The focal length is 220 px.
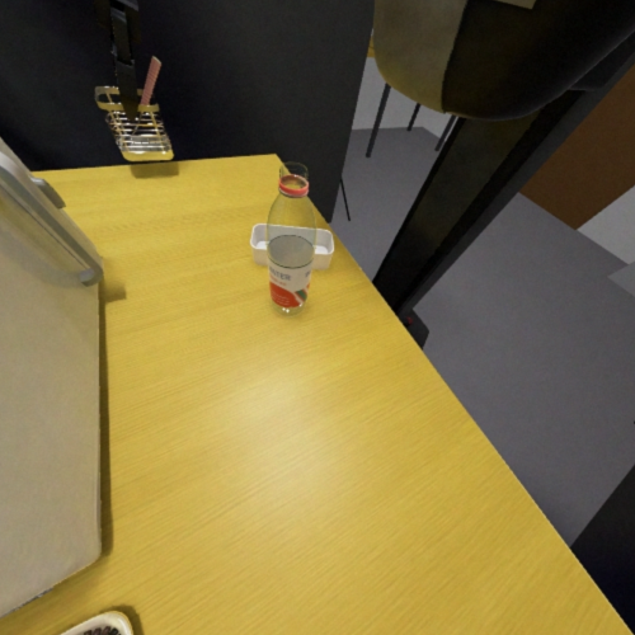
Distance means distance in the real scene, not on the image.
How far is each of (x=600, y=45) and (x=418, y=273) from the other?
0.431 meters

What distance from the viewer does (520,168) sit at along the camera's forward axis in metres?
0.358

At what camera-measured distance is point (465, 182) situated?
16.44 inches

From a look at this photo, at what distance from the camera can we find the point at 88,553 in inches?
7.79

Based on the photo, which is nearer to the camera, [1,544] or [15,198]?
[1,544]

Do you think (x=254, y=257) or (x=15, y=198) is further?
(x=254, y=257)

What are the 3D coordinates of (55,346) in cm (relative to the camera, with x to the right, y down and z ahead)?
(-27.3, 2.8, 23.3)

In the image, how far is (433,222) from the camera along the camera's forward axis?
502 mm

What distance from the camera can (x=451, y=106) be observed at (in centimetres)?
22.3

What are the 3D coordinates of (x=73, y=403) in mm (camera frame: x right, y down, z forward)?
(-252, 87, 232)

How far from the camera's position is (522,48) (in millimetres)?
171

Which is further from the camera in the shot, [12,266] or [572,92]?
[572,92]

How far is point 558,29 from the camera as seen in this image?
6.28 inches

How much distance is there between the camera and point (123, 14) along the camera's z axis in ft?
1.120

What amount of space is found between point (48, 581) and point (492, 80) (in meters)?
0.529

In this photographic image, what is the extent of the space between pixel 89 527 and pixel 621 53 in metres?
0.723

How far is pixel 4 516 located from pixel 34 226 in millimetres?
290
